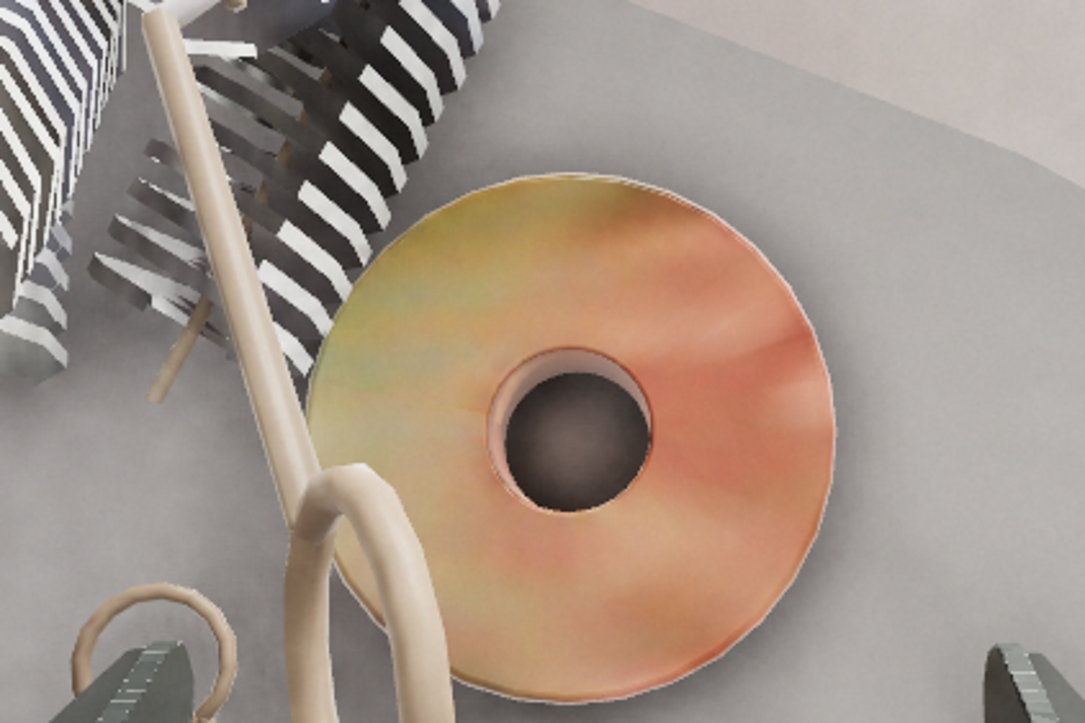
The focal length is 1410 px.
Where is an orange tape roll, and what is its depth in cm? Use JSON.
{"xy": [710, 384], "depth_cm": 11.8}
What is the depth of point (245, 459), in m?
0.132
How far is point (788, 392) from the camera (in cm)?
11.8
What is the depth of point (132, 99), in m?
0.137
